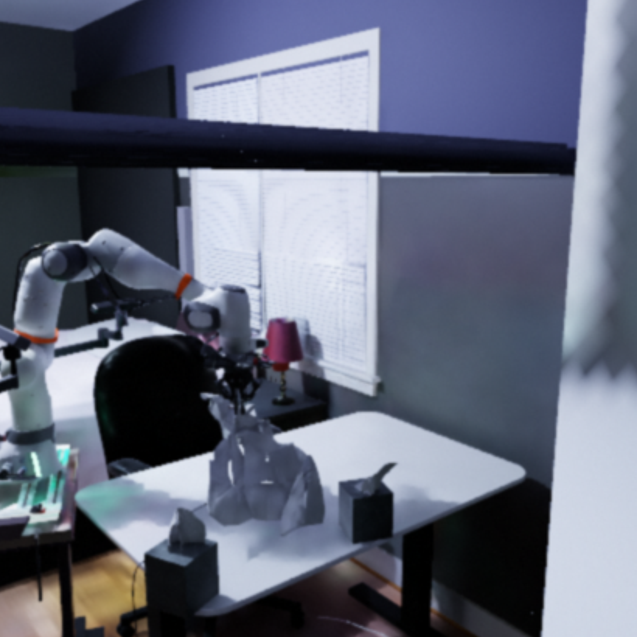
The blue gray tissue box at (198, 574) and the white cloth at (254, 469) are 1.4 ft apart.
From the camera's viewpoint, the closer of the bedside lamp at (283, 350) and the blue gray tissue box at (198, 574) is the blue gray tissue box.
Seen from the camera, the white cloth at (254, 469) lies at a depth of 6.1 ft.
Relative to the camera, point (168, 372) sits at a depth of 8.9 ft.
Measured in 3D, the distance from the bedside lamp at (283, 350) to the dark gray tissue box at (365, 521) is 4.4 ft.
